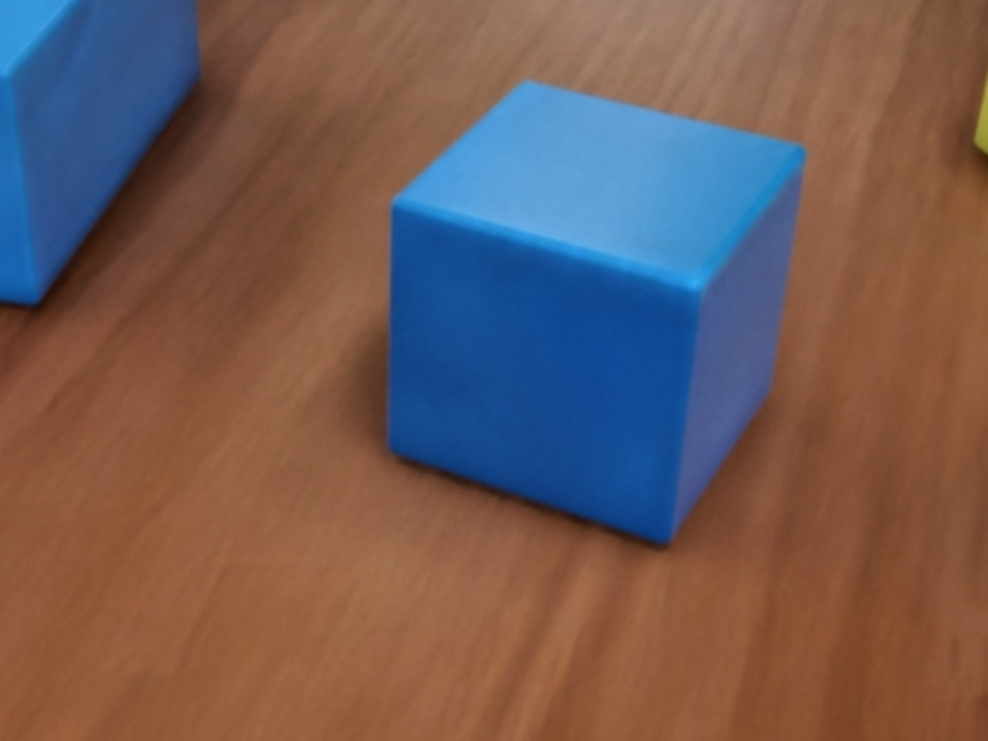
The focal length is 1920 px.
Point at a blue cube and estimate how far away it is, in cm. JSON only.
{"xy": [664, 275], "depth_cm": 16.3}
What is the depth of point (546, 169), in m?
0.18
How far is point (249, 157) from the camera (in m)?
0.24
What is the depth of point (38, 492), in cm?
18.8
